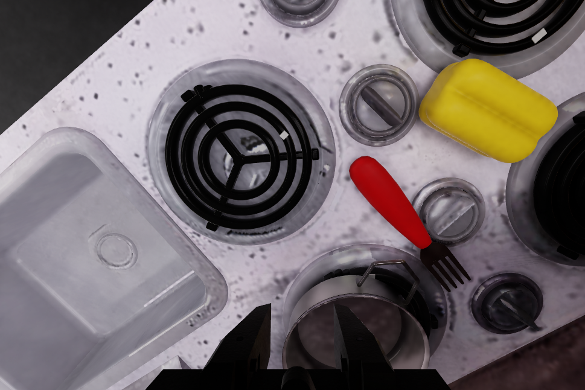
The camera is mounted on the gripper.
From the hand camera's perspective, the red handled utensil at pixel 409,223 is offset from the gripper centerline by 5.1 centimeters up.
In the photo, the red handled utensil is found to the right of the gripper.
Measured left/right from the fingertips, the spot at pixel 399,288 sits 7.7 centimeters right.
The side offset from the fingertips to the spot at pixel 232,108 works out to 4.7 centimeters left.
Lining up the fingers on the knob near 374,106 means moving them 4.7 centimeters right and 12.8 centimeters up.
The approach depth from the fingertips to the red handled utensil is about 3.8 centimeters.
